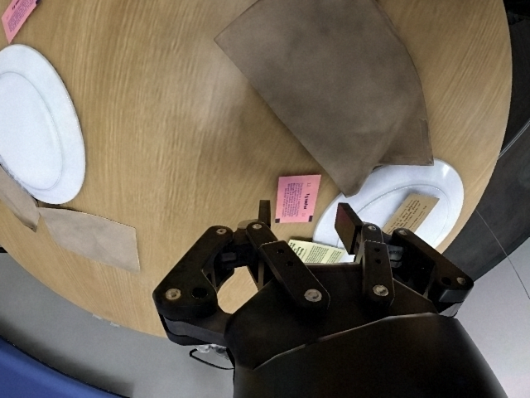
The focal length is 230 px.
Relative to the gripper, how far over to the left or right is the spot at (x=79, y=186)? Say it as you would aloud. left by twenty-two centimetres
Which way is the spot at (x=120, y=167), left or right of the gripper jaws? left
Based on the hand-eye camera, up or down to aim at the spot at (x=180, y=176)? up
Under 1 centimetre from my fingertips to the pink packet seen at (x=296, y=204)? no
